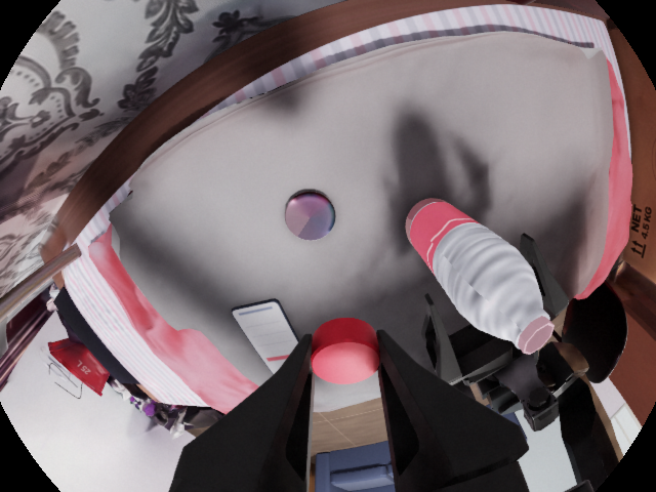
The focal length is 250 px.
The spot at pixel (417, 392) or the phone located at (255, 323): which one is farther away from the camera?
The phone located at (255, 323), I'd say.
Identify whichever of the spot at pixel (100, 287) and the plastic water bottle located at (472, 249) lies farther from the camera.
The more distant is the spot at pixel (100, 287).
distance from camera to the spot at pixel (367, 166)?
250mm or so.
